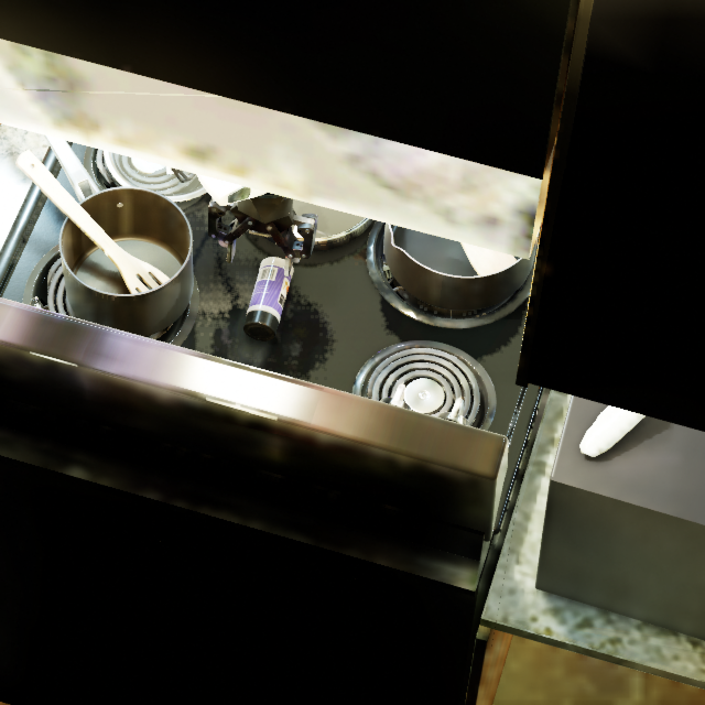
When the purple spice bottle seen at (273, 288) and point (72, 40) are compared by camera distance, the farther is the purple spice bottle seen at (273, 288).
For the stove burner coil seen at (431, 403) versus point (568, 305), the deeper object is the stove burner coil seen at (431, 403).
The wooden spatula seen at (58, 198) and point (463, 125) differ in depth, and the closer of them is point (463, 125).
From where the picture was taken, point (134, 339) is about 2.92 metres away.
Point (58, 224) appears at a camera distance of 3.36 metres.
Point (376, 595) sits 3.22 metres from the camera.
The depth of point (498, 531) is 3.13 metres.
